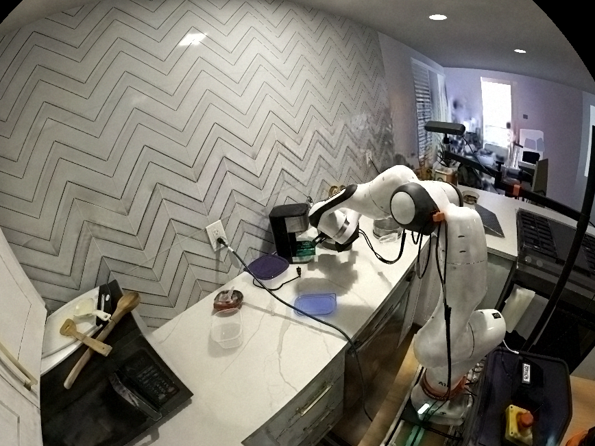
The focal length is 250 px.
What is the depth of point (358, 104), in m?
1.433
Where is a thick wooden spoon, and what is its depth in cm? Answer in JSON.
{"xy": [124, 307], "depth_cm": 58.5}
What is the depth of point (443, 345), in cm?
42.2
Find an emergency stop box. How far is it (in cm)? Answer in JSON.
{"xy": [508, 419], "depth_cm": 33.1}
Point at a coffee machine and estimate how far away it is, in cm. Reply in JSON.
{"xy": [295, 213], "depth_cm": 106.1}
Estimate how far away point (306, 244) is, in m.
1.177
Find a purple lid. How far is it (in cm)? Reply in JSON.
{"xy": [262, 265], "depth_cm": 114.2}
